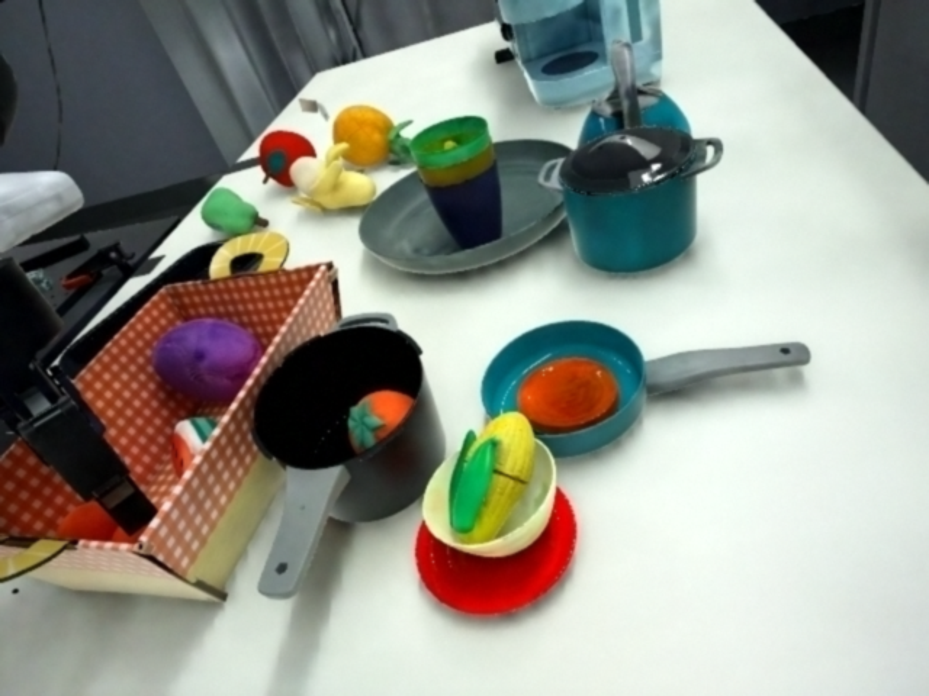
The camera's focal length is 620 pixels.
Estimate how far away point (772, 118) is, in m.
0.684
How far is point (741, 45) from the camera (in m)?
0.870
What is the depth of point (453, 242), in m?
0.666
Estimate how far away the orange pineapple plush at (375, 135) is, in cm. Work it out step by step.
Actual size ≈ 9.9 cm
Edges: (332, 135), (400, 135)
Size in pixels = 400 − 332 = 68 px
Depth = focal length × actual size ÷ size in pixels = 620 × 9.9 ÷ 68 = 90.3 cm
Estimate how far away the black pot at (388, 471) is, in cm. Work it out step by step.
Actual size ≈ 12.1 cm
Edges: (268, 377), (379, 520)
Size in pixels = √((379 − 268)² + (520 − 377)²) = 181 px
Depth = focal length × actual size ÷ size in pixels = 620 × 12.1 ÷ 181 = 41.4 cm
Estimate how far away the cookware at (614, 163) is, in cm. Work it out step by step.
Actual size ≈ 11.0 cm
Edges: (560, 177), (695, 143)
Size in pixels = √((695 − 560)² + (177 − 143)²) = 139 px
Depth = focal length × actual size ÷ size in pixels = 620 × 11.0 ÷ 139 = 49.1 cm
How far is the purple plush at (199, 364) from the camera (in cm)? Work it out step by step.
Actual size ≈ 7.0 cm
Edges: (181, 392), (228, 322)
Size in pixels = √((228 − 181)² + (392 − 322)²) = 84 px
Depth = focal length × actual size ÷ size in pixels = 620 × 7.0 ÷ 84 = 51.7 cm
